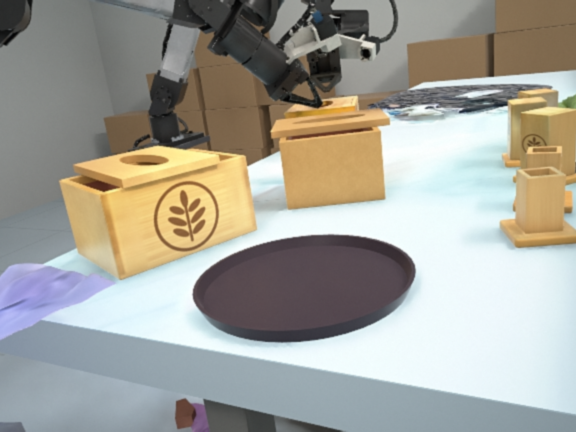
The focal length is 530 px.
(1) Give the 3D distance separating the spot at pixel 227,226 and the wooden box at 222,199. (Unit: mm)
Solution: 30 millimetres.
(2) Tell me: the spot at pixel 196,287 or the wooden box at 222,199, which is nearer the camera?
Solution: The spot at pixel 196,287.
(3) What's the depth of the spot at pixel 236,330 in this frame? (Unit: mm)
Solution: 365 millimetres.
